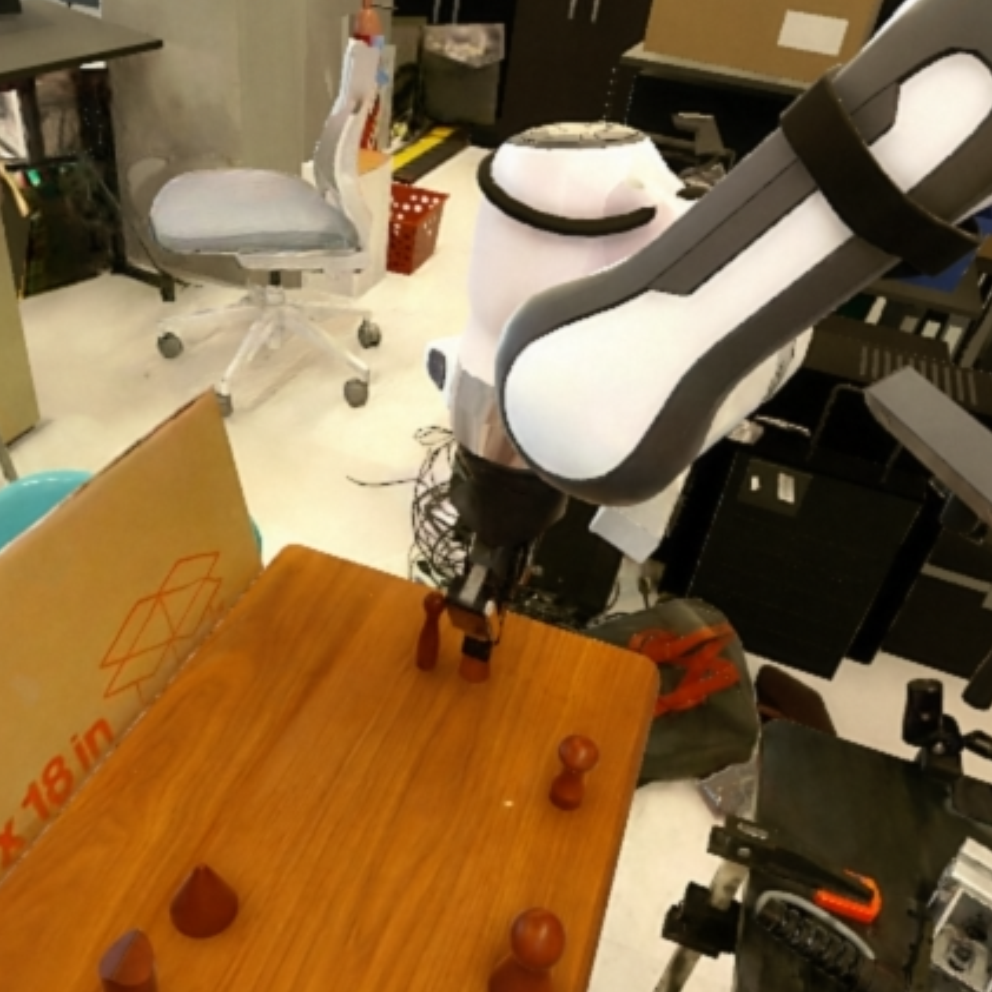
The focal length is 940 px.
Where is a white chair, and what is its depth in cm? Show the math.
Pixel: (248, 201)
Endpoints: (149, 227), (371, 227)
Apparent size = 371 - 149 = 222 px
Real size: about 51.9 cm
Distance = focal length * real size / apparent size = 940 * 51.9 / 222 = 219.8 cm
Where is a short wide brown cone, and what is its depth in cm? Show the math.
Pixel: (217, 908)
Endpoints: (183, 932), (225, 879)
Apparent size = sqrt((225 - 183)^2 + (932 - 879)^2) = 68 px
Real size: about 3.7 cm
Distance = focal length * real size / apparent size = 940 * 3.7 / 68 = 51.1 cm
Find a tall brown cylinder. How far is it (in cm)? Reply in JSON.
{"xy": [130, 964], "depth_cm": 46.0}
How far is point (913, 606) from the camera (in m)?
1.83
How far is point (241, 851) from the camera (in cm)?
59.5
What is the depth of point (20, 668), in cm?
58.8
